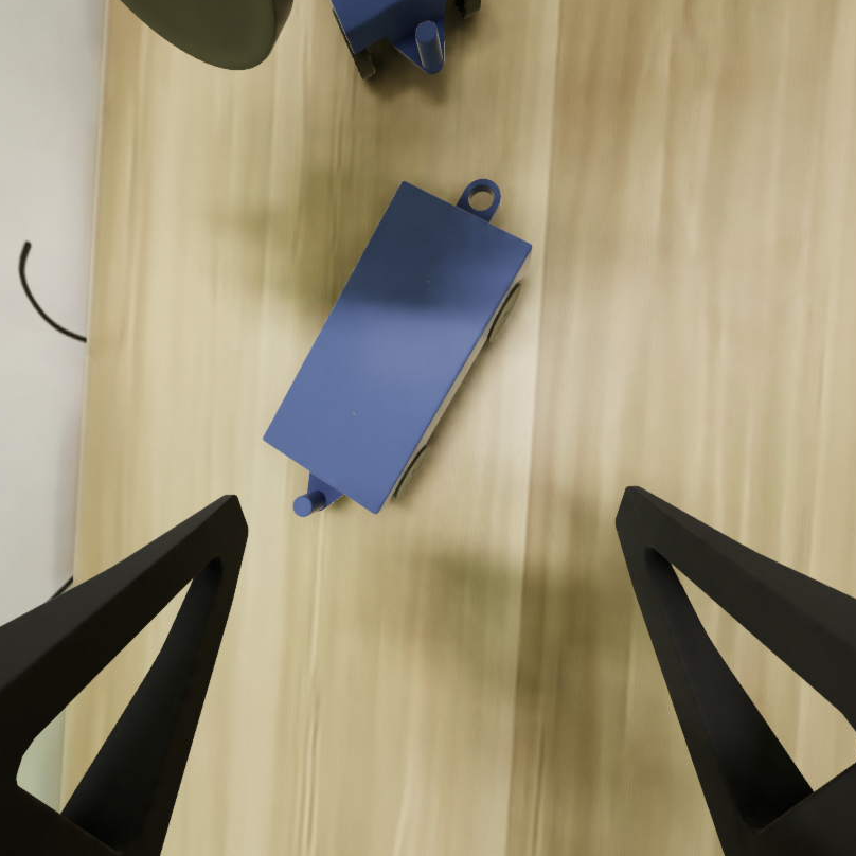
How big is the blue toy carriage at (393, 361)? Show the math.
Real size ≈ 19.5 cm
Opposite edges: (311, 513), (491, 181)
Size in pixels = √((491 − 311)² + (513 − 181)²) = 378 px
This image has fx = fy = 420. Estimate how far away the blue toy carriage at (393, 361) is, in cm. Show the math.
Depth = focal length × real size / size in pixels = 420 × 19.5 / 378 = 21.7 cm
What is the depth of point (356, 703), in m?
0.255
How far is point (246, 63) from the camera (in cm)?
7.7
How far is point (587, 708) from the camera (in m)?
0.231
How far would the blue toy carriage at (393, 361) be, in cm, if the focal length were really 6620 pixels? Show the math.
Depth = focal length × real size / size in pixels = 6620 × 19.5 / 378 = 341.5 cm
